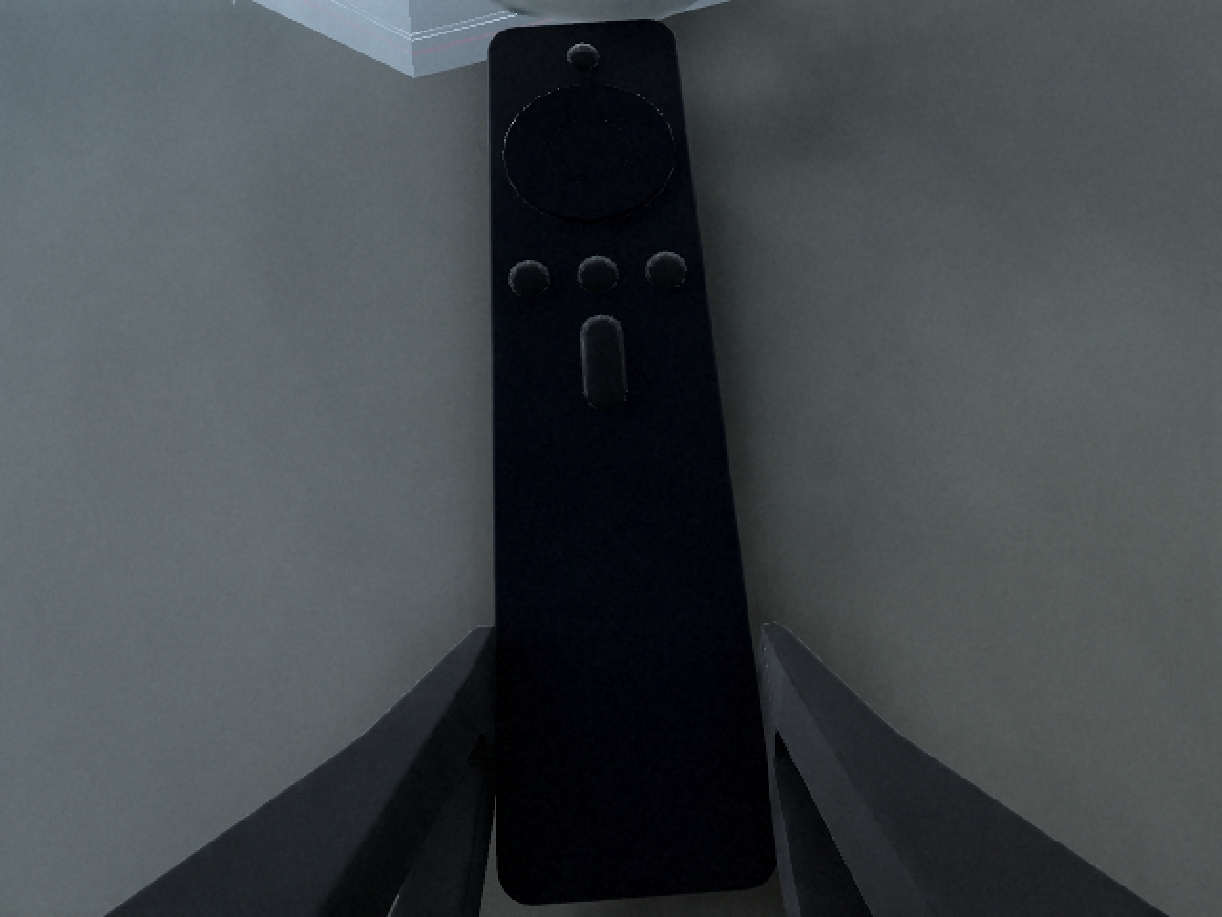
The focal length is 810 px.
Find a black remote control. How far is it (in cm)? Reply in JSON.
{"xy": [592, 619], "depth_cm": 11.5}
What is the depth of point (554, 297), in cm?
13.5
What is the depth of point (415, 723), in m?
0.08
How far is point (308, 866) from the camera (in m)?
0.06
